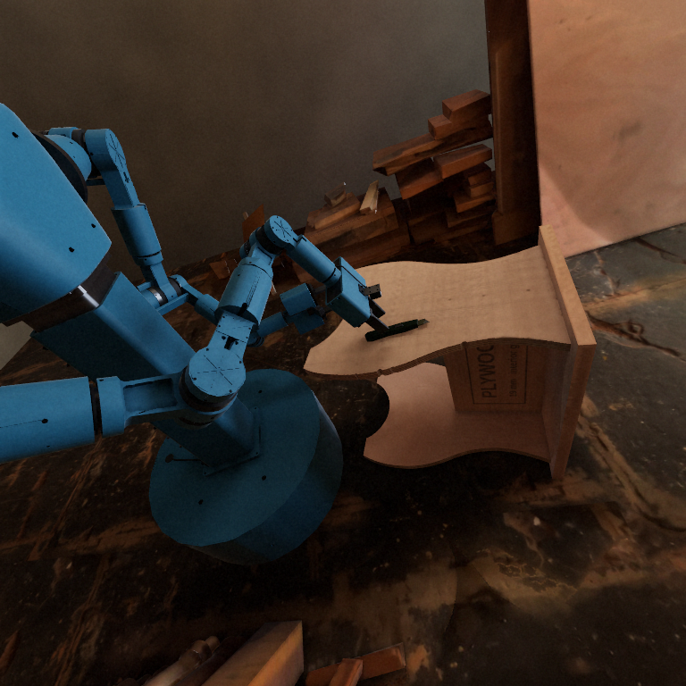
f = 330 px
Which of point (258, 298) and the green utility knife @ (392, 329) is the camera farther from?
The green utility knife @ (392, 329).
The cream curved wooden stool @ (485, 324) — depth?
69.4 cm.
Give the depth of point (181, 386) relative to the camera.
43.5 cm.
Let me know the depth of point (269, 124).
210.0 cm.
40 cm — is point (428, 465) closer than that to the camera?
No.
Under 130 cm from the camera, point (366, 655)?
Yes.
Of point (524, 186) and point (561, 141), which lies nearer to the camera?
Point (561, 141).
